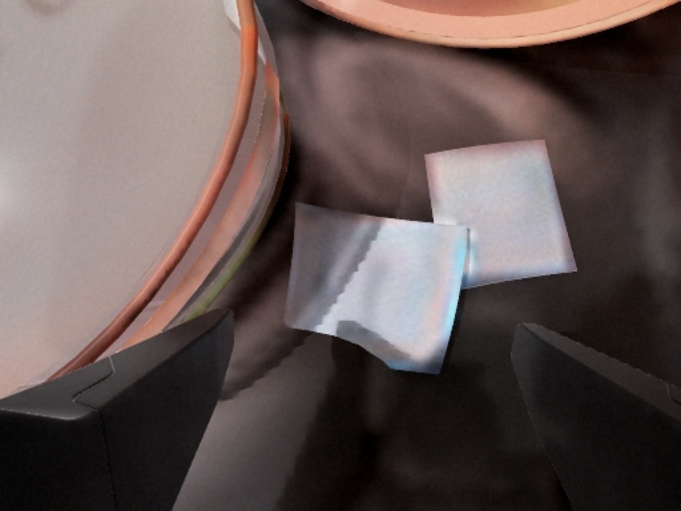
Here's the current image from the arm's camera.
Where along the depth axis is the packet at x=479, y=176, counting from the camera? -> 156 millimetres
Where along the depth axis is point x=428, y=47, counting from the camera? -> 166 millimetres
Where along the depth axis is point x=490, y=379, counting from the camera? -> 148 millimetres
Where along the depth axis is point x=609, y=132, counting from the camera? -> 161 millimetres
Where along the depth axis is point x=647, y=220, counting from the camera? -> 156 millimetres
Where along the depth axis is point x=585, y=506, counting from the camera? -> 80 millimetres
